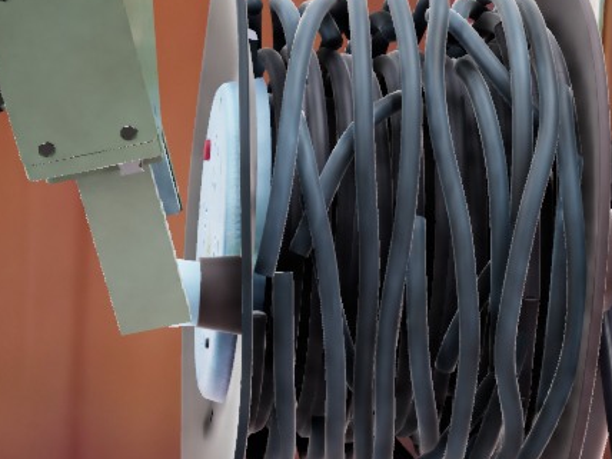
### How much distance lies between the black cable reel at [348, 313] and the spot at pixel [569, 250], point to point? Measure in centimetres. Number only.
8.4

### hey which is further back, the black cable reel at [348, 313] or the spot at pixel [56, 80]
black cable reel at [348, 313]

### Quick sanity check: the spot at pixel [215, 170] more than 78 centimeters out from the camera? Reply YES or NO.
YES

